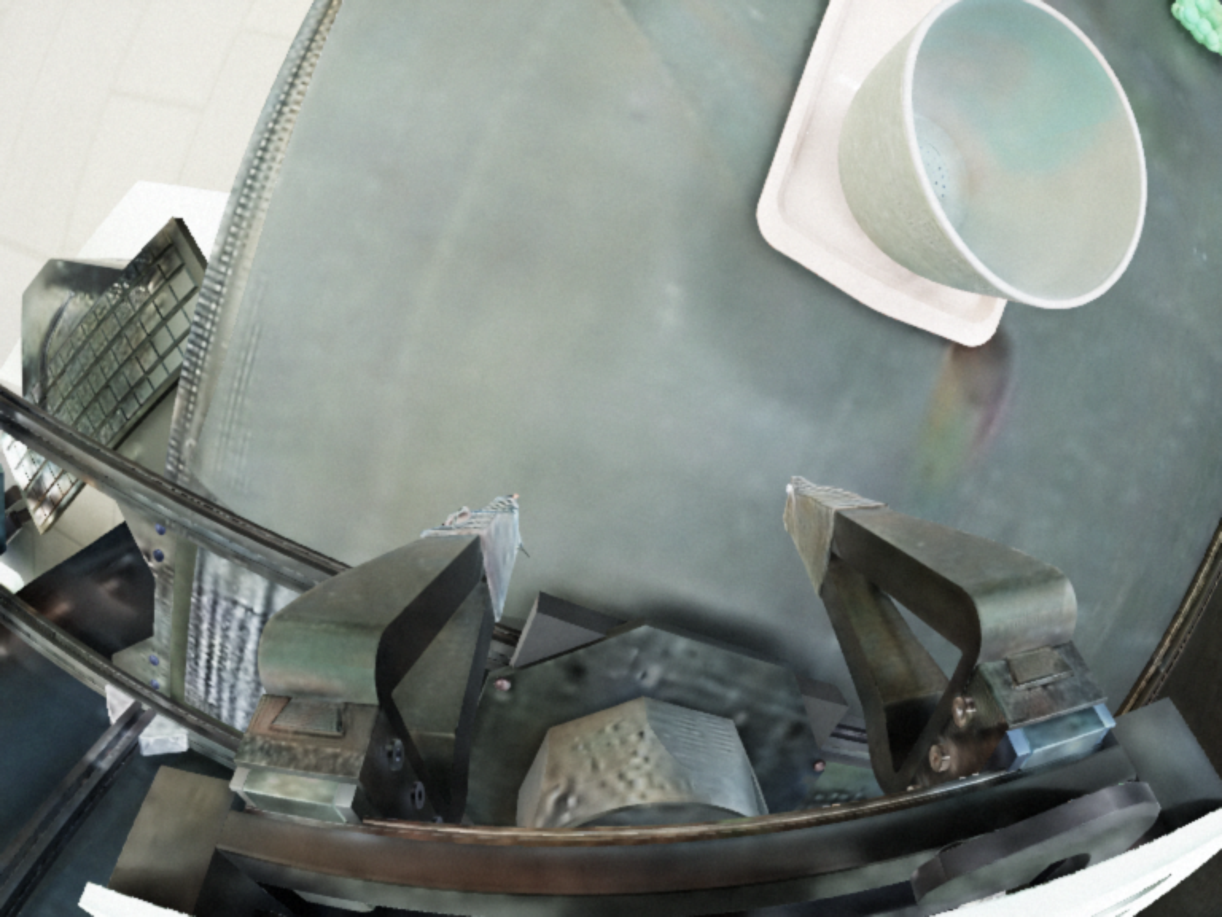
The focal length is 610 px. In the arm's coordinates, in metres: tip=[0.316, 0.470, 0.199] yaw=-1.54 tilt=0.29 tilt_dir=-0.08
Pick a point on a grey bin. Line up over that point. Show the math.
Grey bin: pixel (960, 166)
Going straight down, the gripper lands at: (622, 401)
Offset right in the picture ≈ 0.182 m
Offset up in the picture ≈ 0.123 m
Picture right, in the arm's axes = (cos(yaw), sin(yaw)) = (cos(-1.54), sin(-1.54)) = (0.031, -1.000)
Picture up, in the arm's axes = (-sin(yaw), cos(yaw)) = (1.000, 0.031)
Move = offset right × picture right + offset up × picture up = 0.182 × (0.031, -1.000) + 0.123 × (1.000, 0.031) = (0.129, -0.178) m
New position = tip + move = (0.316, 0.470) + (0.129, -0.178) = (0.445, 0.292) m
Distance to move = √(0.129² + (-0.178)²) = 0.220 m
Lined up already (within 0.02 m)? 0.220 ≥ 0.02, so no
